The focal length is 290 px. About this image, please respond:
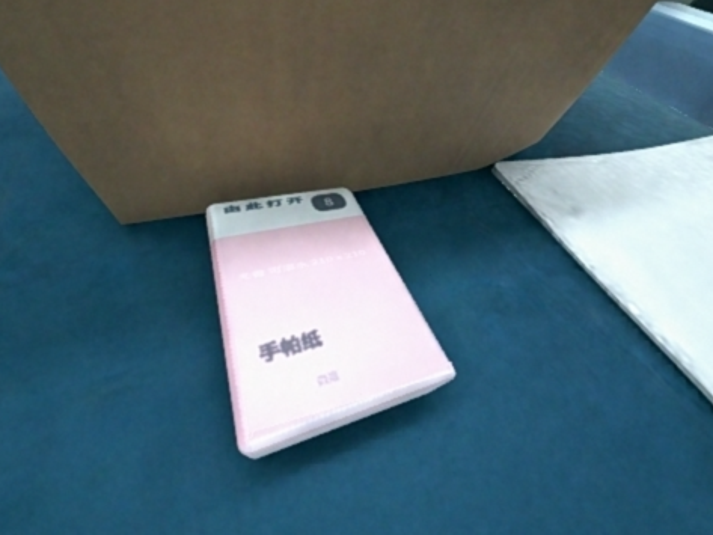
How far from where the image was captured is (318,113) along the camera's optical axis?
0.325ft

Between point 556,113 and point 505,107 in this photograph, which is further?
point 556,113

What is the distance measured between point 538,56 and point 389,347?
13.2 centimetres

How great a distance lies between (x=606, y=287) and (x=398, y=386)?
11.6 cm

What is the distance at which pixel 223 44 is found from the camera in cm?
7.2

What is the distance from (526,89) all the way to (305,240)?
0.125 meters

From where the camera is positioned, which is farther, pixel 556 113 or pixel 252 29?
pixel 556 113

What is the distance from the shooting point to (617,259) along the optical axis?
14.7 cm

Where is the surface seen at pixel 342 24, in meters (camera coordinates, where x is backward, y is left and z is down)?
(-0.081, 0.006, -0.067)

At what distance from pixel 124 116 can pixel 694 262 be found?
0.237 metres

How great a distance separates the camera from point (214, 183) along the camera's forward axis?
102 millimetres

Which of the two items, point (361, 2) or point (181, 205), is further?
point (181, 205)

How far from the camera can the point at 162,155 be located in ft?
0.280

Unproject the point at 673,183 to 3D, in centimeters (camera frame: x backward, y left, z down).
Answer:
(-20.0, -18.3, -4.9)

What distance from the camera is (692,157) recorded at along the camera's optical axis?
0.739ft

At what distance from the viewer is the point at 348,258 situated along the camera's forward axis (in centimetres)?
8.7

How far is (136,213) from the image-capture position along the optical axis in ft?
0.322
